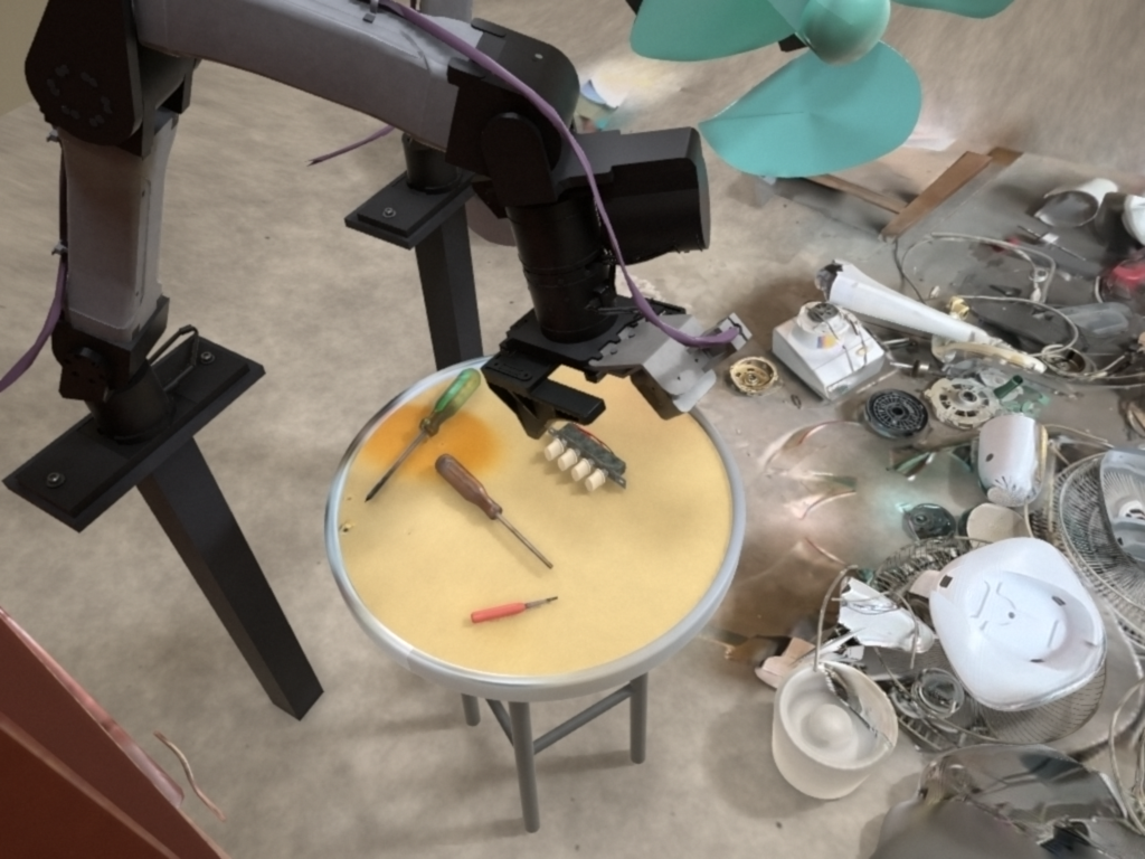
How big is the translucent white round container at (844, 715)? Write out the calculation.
True size: about 17.3 cm
Edge pixels: (835, 662), (835, 798)
Size in the image = 798 - 662 = 136 px
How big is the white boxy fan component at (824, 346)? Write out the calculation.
True size: about 17.6 cm
Edge pixels: (798, 314), (856, 385)
Size in the image = sqrt((856 - 798)^2 + (385 - 314)^2) = 92 px
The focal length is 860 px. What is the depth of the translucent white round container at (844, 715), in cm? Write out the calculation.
Depth = focal length * true size / size in the image = 860 * 17.3 / 136 = 109.4 cm
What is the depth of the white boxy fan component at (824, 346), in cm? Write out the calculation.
Depth = focal length * true size / size in the image = 860 * 17.6 / 92 = 164.5 cm
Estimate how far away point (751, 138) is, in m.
0.86
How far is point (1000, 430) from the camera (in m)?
1.46
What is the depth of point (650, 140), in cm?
51.3
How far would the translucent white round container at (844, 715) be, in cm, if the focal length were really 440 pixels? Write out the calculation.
Depth = focal length * true size / size in the image = 440 * 17.3 / 136 = 56.0 cm
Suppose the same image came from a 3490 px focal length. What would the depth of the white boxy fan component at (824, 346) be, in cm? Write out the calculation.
Depth = focal length * true size / size in the image = 3490 * 17.6 / 92 = 667.7 cm
